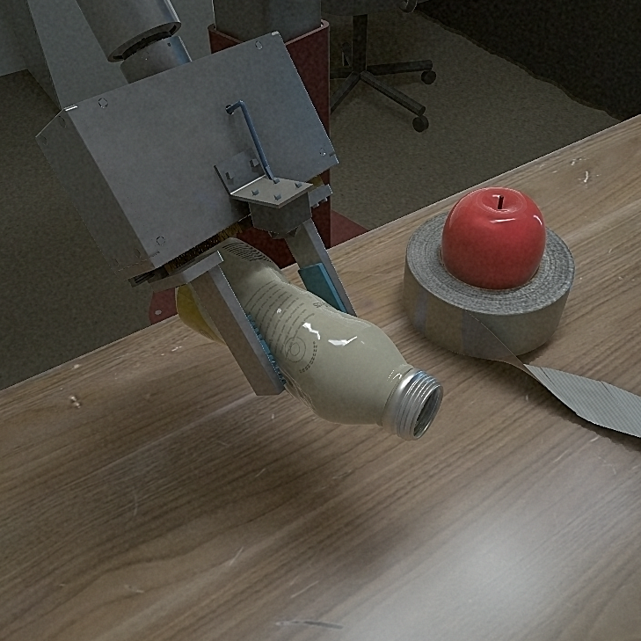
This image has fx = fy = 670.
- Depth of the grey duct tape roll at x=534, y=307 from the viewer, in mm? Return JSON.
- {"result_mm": 493}
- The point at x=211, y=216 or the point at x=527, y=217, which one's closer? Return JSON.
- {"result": "point at x=211, y=216"}
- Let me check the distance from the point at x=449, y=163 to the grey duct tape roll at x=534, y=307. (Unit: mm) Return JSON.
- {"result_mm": 1878}
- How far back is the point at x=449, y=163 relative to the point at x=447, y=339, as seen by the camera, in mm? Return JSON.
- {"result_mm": 1753}
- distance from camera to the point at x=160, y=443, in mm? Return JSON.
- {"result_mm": 474}
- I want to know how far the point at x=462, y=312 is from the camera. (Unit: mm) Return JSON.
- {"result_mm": 496}
